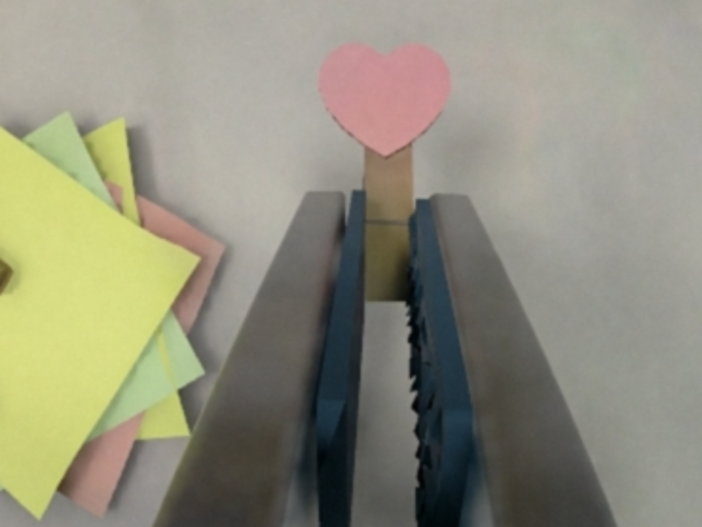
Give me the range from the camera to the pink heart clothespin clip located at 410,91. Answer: Depth: 8.9cm.
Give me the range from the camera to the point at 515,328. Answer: Depth: 5.3cm.
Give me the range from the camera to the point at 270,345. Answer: Depth: 5.1cm.
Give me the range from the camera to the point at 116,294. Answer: Depth: 14.1cm.
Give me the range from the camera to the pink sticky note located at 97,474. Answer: Depth: 14.4cm.
